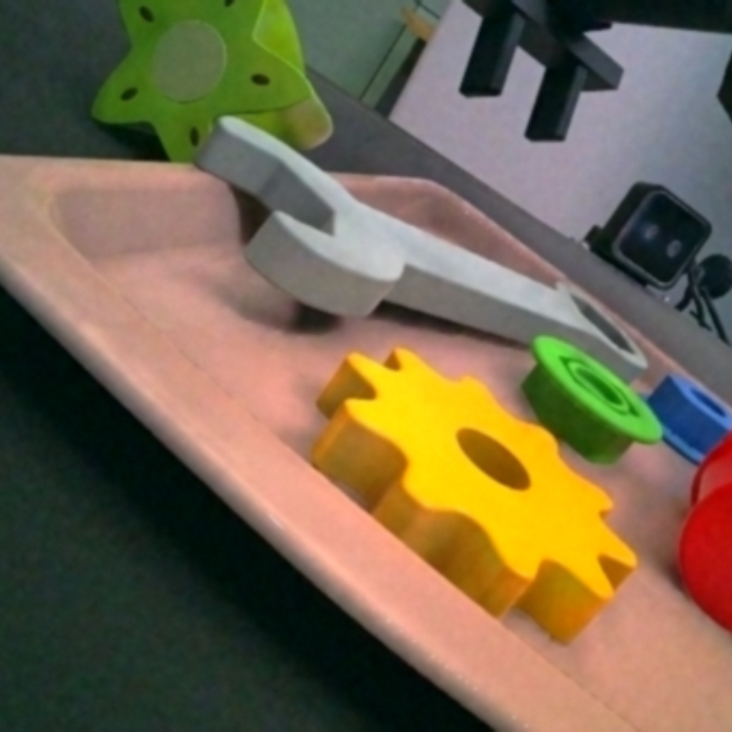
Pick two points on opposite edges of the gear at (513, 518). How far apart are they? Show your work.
True size: about 5.1 cm
Edge pixels: (336, 371), (610, 599)
Size in the image = sqrt((610 - 336)^2 + (599 - 371)^2) = 356 px
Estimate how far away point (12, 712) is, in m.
0.067
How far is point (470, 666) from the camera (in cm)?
8.4
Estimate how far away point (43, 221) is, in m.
0.104
